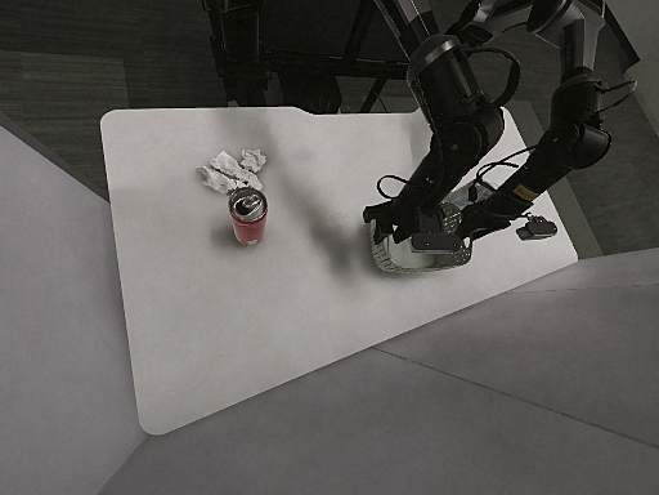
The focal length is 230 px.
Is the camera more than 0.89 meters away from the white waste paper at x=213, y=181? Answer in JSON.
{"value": false}
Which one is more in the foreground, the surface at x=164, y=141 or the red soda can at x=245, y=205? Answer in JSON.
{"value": "red soda can at x=245, y=205"}
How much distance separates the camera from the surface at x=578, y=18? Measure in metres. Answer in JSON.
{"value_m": 0.365}
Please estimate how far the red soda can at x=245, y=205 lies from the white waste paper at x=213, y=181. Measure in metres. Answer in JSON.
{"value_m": 0.174}
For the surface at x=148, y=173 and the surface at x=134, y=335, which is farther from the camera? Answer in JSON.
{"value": "surface at x=148, y=173"}
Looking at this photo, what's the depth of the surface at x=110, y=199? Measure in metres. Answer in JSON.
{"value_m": 0.425}
